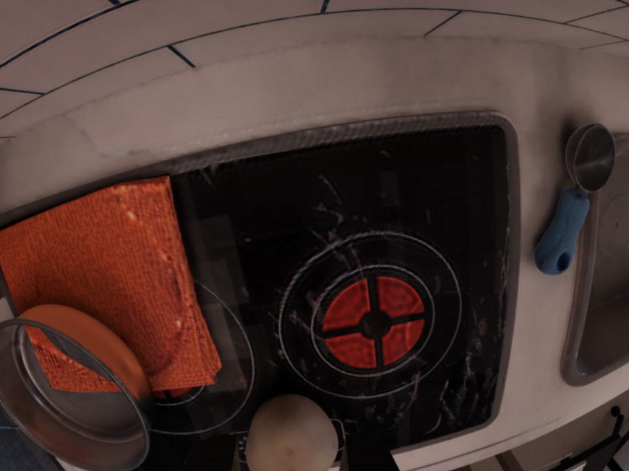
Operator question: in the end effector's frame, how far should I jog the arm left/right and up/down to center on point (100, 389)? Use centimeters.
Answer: It's 10.4 cm left and 3.8 cm down in the gripper's frame.
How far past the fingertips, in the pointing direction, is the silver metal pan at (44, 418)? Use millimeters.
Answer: The silver metal pan at (44, 418): 46 mm.
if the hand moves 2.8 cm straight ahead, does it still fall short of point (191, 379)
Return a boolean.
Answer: True
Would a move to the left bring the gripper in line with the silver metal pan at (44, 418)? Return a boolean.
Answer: True
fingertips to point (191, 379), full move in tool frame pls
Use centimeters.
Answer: In the end effector's own frame, reaching point (191, 379) takes a move of 4.9 cm left, 2.7 cm down and 6.1 cm forward.
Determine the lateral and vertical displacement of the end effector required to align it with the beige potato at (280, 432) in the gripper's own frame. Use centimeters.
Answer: You'd move 0.5 cm left and 3.8 cm down.
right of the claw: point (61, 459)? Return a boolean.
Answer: False
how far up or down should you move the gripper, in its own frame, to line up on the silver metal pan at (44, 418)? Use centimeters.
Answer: It's 6.1 cm down.
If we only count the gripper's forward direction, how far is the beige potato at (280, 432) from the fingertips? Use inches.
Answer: 1.6 in in the pointing direction.
